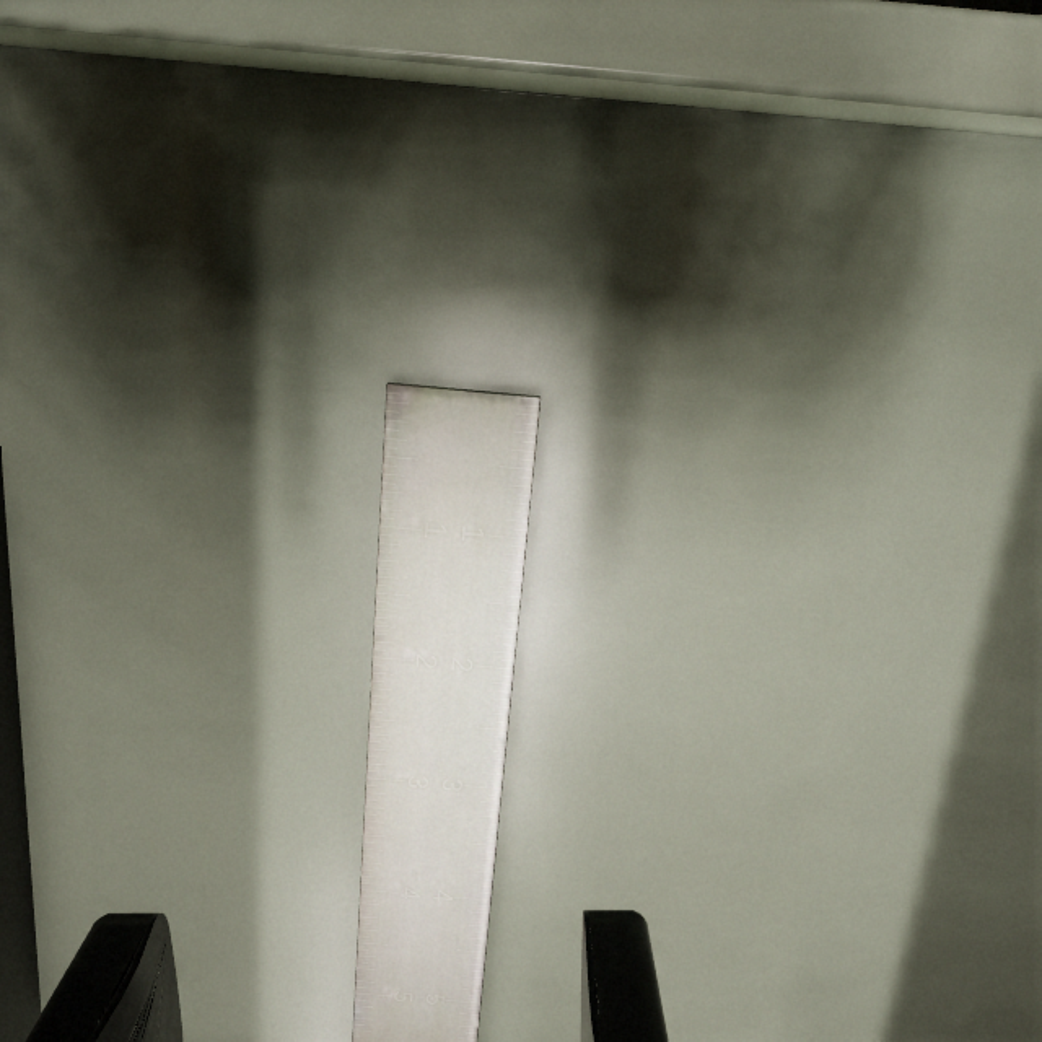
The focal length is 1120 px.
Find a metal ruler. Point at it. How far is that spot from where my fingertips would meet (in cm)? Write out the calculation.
Where the fingertips would meet: pixel (383, 966), depth: about 12.8 cm
Metal ruler: pixel (437, 489), depth: about 19.4 cm
Ahead = object depth - fingertip depth = 19.4 - 12.8 = 6.6 cm
Right of the fingertips: about 0.1 cm
Down from the fingertips: about -5.6 cm
Straight-line distance = sqrt(ahead^2 + right^2 + down^2) = sqrt(6.6^2 + 0.1^2 + (-5.6)^2) = 8.7 cm
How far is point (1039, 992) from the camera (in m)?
0.231
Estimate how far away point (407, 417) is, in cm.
18.9
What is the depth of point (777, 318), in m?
0.186
